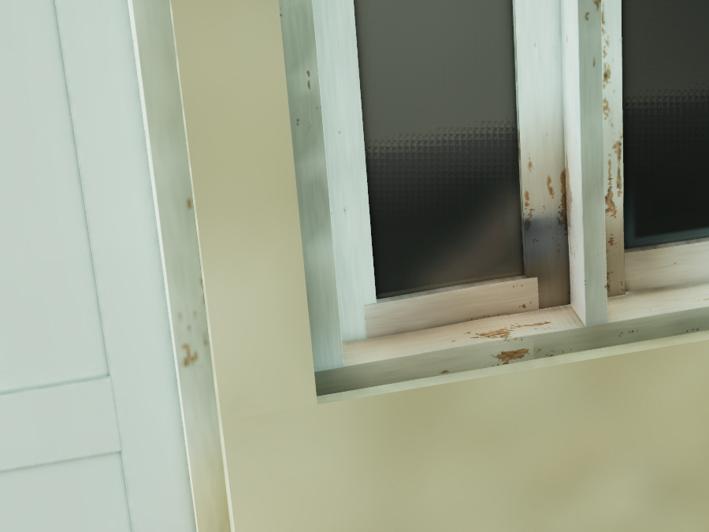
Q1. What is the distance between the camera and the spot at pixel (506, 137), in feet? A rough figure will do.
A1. ~11 ft

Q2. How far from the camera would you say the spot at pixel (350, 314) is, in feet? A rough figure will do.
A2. ~11 ft

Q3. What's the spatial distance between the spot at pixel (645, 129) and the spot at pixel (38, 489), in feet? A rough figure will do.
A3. ~4 ft

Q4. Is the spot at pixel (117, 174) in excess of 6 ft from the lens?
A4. yes

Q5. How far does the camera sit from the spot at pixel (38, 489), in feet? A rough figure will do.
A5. ~11 ft

